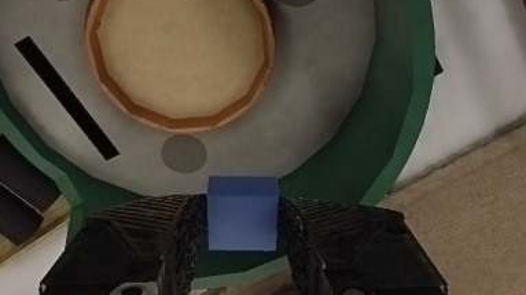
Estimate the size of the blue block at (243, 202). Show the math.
True size ≈ 2.6 cm
Opposite edges: (243, 175), (243, 249)
Size in the image = 249 − 175 = 74 px
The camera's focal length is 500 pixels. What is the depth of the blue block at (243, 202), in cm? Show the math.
Distance = focal length × true size / size in the image = 500 × 2.6 / 74 = 17.6 cm
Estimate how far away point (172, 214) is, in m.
0.13
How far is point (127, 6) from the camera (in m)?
0.20
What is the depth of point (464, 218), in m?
0.31
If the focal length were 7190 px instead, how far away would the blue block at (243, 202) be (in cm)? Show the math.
Distance = focal length × true size / size in the image = 7190 × 2.6 / 74 = 252.6 cm
